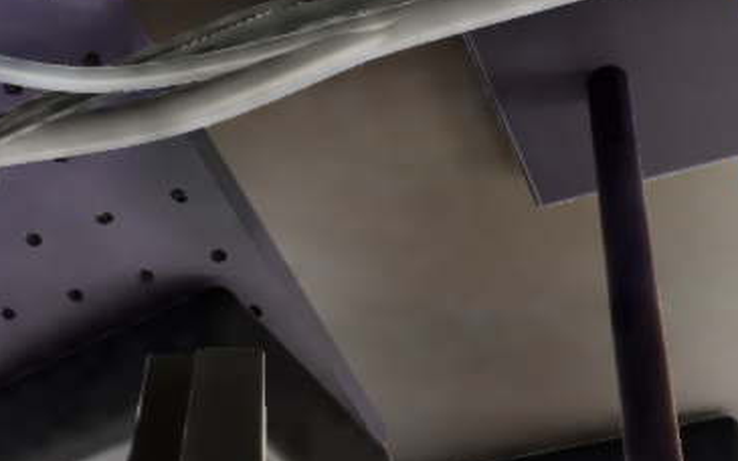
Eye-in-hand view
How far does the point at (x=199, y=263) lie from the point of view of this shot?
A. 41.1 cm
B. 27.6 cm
A. 41.1 cm
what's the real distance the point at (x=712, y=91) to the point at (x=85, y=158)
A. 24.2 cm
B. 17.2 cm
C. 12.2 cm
B. 17.2 cm
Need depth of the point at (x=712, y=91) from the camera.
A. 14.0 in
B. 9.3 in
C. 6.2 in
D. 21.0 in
A. 14.0 in
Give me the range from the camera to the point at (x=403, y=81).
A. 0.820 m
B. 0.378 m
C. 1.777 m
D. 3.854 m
B. 0.378 m
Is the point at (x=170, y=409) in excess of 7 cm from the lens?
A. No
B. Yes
B. Yes
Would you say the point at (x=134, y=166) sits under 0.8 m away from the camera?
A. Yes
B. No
A. Yes
